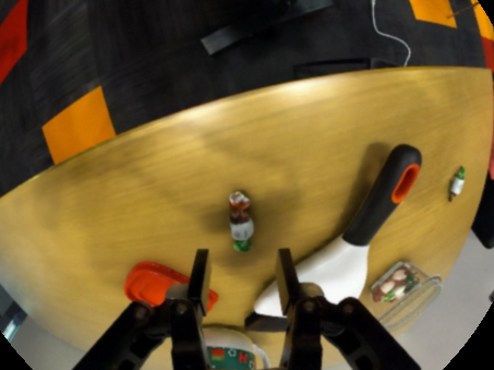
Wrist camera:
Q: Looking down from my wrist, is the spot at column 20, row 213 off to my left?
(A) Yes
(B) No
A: A
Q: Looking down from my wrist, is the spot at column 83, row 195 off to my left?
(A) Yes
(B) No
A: A
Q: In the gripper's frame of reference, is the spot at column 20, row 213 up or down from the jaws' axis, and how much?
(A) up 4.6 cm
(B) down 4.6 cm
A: B
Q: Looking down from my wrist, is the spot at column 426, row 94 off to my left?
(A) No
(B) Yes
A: A
